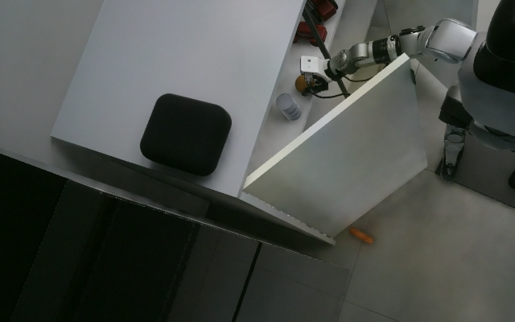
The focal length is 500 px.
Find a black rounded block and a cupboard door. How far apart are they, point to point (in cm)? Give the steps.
Black rounded block: pixel (173, 135), depth ≈ 111.5 cm
Cupboard door: pixel (329, 170), depth ≈ 136.3 cm
Offset across the image ≈ 39.0 cm
Depth offset = 136.3 - 111.5 = 24.8 cm
Total distance = sqrt(offset across the image^2 + depth offset^2) = sqrt(39.0^2 + 24.8^2) = 46.2 cm
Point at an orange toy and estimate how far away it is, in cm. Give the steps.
Position in the image: (364, 238)
Edge pixels: (350, 229), (372, 242)
Span in pixels = sqrt((372 - 350)^2 + (242 - 229)^2) = 26 px
Physical span ≈ 10.1 cm
Distance from the camera = focal length * physical span / span in pixels = 500 * 10.1 / 26 = 194.2 cm
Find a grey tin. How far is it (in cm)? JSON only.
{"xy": [294, 110], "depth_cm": 142.5}
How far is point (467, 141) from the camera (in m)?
1.984
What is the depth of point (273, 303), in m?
1.216
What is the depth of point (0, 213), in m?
0.604
